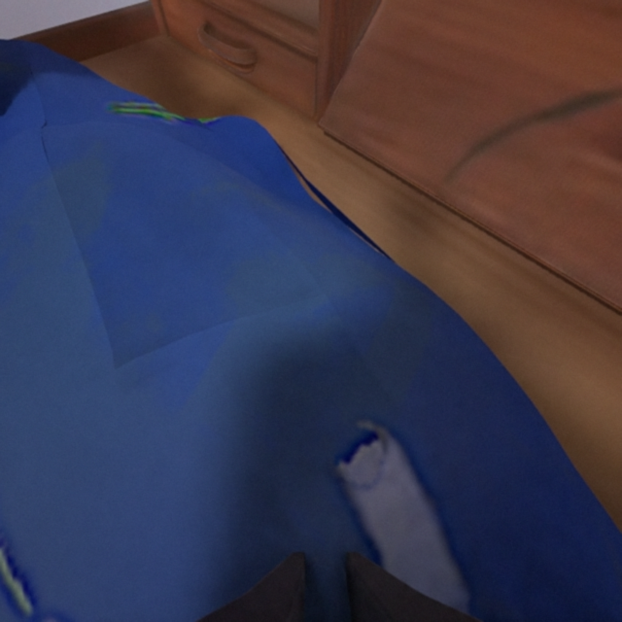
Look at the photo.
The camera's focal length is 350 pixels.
How far off is the wooden drawer at (265, 57) from whoever took this picture, in m? 0.339 metres.
Tell me if the spot at (133, 297) is nearer to the camera than 0.2 metres. Reply YES or NO. YES.
I'd like the distance from the camera to the spot at (192, 466). Report lengths in m. 0.094 metres.
Please report the distance between the lens and the spot at (98, 183). Report lengths in m. 0.139 metres.
